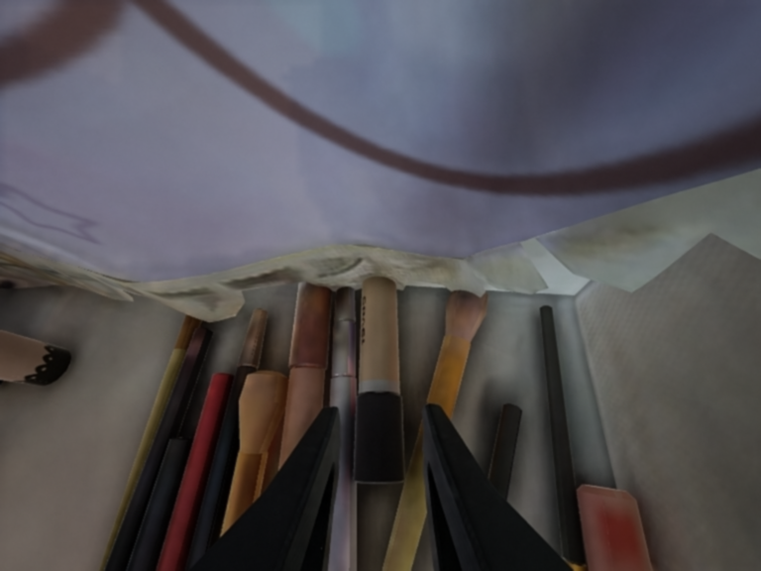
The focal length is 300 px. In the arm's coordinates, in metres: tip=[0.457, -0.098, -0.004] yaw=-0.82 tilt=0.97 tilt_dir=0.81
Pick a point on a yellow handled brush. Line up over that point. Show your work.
Yellow handled brush: pixel (466, 309)
Going straight down, the gripper lands at: (384, 421)
Error right in the image ≈ 0.035 m
Error up in the image ≈ 0.044 m
Image right, in the arm's axes = (cos(yaw), sin(yaw)) = (cos(-0.82), sin(-0.82)) = (0.682, -0.731)
Image up, in the arm's axes = (-sin(yaw), cos(yaw)) = (0.731, 0.682)
Move = error right · image right + error up · image up = 0.035 · (0.682, -0.731) + 0.044 · (0.731, 0.682) = (0.056, 0.004) m
New position = tip + move = (0.457, -0.098) + (0.056, 0.004) = (0.513, -0.094) m
Distance to move = √(0.056² + 0.004²) = 0.056 m
Already lined up (within 0.02 m)? 0.056 ≥ 0.02, so no
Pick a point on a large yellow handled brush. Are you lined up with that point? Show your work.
Large yellow handled brush: pixel (260, 428)
Going straight down, the gripper lands at: (384, 421)
Error right in the image ≈ -0.047 m
Error up in the image ≈ -0.002 m
Image right, in the arm's axes = (cos(yaw), sin(yaw)) = (cos(-0.82), sin(-0.82)) = (0.682, -0.731)
Image up, in the arm's axes = (-sin(yaw), cos(yaw)) = (0.731, 0.682)
Move = error right · image right + error up · image up = -0.047 · (0.682, -0.731) + (-0.002) · (0.731, 0.682) = (-0.034, 0.033) m
New position = tip + move = (0.457, -0.098) + (-0.034, 0.033) = (0.423, -0.065) m
Distance to move = √((-0.034)² + 0.033²) = 0.047 m
Lined up (within 0.02 m)? 0.047 ≥ 0.02, so no
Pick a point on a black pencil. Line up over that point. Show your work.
Black pencil: pixel (177, 456)
Going straight down, the gripper lands at: (384, 421)
Error right in the image ≈ -0.082 m
Error up in the image ≈ -0.011 m
Image right, in the arm's axes = (cos(yaw), sin(yaw)) = (cos(-0.82), sin(-0.82)) = (0.682, -0.731)
Image up, in the arm's axes = (-sin(yaw), cos(yaw)) = (0.731, 0.682)
Move = error right · image right + error up · image up = -0.082 · (0.682, -0.731) + (-0.011) · (0.731, 0.682) = (-0.064, 0.052) m
New position = tip + move = (0.457, -0.098) + (-0.064, 0.052) = (0.393, -0.046) m
Distance to move = √((-0.064)² + 0.052²) = 0.082 m
Already lined up (within 0.02 m)? 0.082 ≥ 0.02, so no
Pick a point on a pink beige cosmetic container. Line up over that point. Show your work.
Pink beige cosmetic container: pixel (41, 360)
Going straight down, the gripper lands at: (384, 421)
Error right in the image ≈ -0.158 m
Error up in the image ≈ 0.027 m
Image right, in the arm's axes = (cos(yaw), sin(yaw)) = (cos(-0.82), sin(-0.82)) = (0.682, -0.731)
Image up, in the arm's axes = (-sin(yaw), cos(yaw)) = (0.731, 0.682)
Move = error right · image right + error up · image up = -0.158 · (0.682, -0.731) + 0.027 · (0.731, 0.682) = (-0.088, 0.134) m
New position = tip + move = (0.457, -0.098) + (-0.088, 0.134) = (0.369, 0.036) m
Distance to move = √((-0.088)² + 0.134²) = 0.160 m
Already lined up (within 0.02 m)? 0.160 ≥ 0.02, so no
